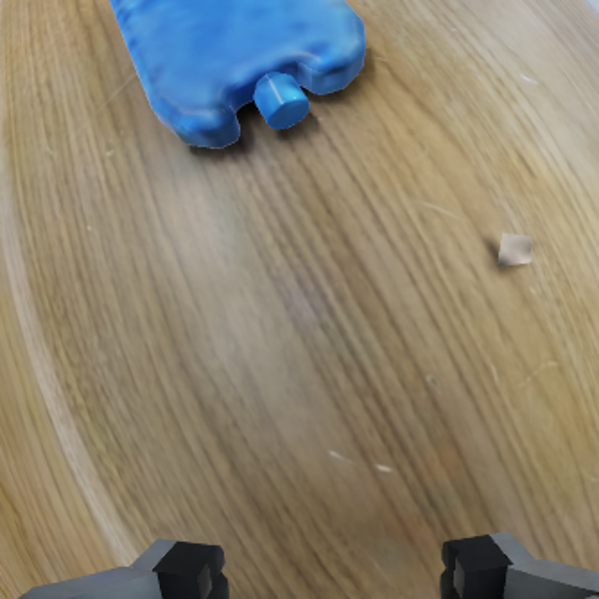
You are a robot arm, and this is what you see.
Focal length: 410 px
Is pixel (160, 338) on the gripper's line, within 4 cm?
no
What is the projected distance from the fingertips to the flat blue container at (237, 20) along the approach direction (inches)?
1.4 in
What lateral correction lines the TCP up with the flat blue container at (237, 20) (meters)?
left 0.039 m
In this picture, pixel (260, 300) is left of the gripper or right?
left
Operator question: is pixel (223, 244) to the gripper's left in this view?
yes
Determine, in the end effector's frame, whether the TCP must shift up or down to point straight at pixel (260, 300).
up
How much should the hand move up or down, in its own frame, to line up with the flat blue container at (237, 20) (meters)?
up 0.178 m
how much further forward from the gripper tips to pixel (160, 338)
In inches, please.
2.2 in
